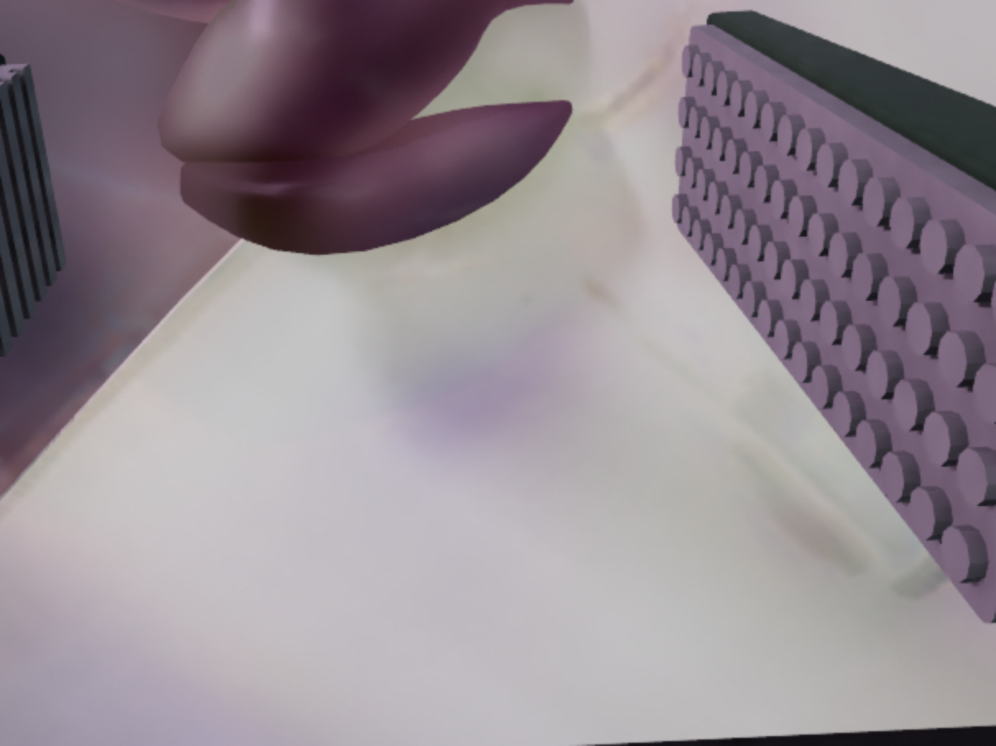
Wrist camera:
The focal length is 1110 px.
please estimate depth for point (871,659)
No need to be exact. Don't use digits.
seven inches
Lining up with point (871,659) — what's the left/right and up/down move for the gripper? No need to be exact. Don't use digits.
right by three inches, down by four inches
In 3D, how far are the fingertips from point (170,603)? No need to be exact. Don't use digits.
three inches
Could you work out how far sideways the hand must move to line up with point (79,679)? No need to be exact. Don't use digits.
left by two inches
